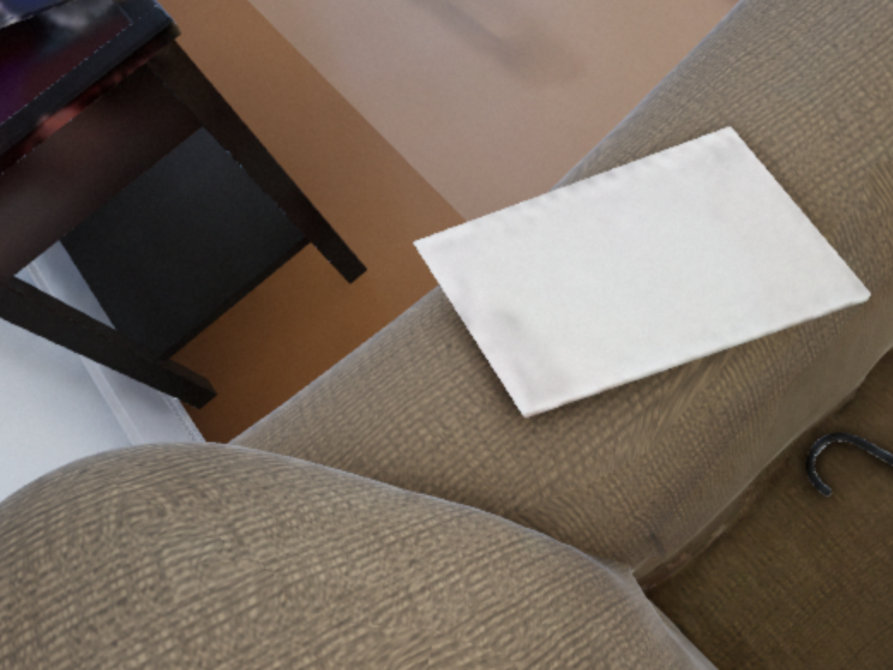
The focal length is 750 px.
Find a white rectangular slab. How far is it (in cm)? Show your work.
Pixel: (727, 276)
Edges: (471, 332), (802, 212)
Size in the image = √((802 − 471)² + (332 − 212)²) = 352 px
True size ≈ 19.7 cm
Distance = focal length × true size / size in the image = 750 × 19.7 / 352 = 42.0 cm
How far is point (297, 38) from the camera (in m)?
1.583
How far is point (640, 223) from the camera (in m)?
0.434
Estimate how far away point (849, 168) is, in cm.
45.7
